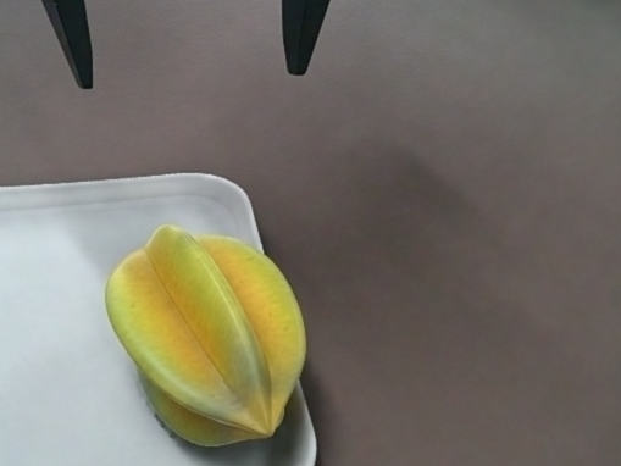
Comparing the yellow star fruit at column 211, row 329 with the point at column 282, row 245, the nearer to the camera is the yellow star fruit at column 211, row 329.
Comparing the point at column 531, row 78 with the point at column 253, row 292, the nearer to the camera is the point at column 253, row 292.
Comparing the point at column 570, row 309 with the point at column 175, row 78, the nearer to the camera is the point at column 570, row 309.
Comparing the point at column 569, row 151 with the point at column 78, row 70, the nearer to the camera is the point at column 78, row 70.
